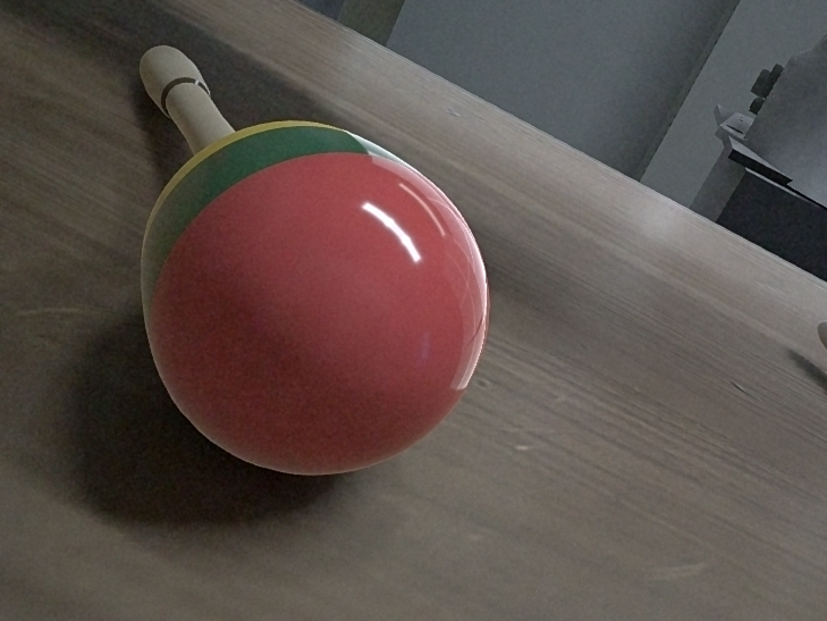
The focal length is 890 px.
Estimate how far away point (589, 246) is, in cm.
33.7
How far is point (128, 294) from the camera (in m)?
0.180
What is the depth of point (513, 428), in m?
0.203
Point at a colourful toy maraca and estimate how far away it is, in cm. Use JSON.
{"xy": [338, 241], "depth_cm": 12.9}
